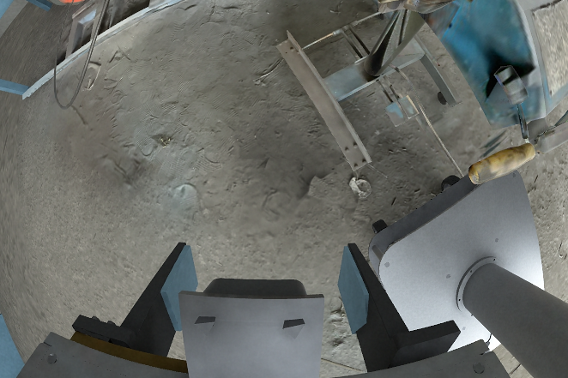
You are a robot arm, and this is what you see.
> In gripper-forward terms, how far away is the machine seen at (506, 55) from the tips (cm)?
9.9 cm
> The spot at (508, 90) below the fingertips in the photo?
No
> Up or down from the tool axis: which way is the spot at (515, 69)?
Up
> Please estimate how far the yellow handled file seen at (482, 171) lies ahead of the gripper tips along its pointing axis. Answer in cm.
9.0 cm
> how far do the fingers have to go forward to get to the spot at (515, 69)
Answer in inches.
3.6 in
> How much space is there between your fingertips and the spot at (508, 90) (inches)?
12.0 in
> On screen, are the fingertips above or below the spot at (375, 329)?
Above
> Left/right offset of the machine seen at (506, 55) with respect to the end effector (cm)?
26.7 cm right
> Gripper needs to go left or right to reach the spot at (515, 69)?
Right
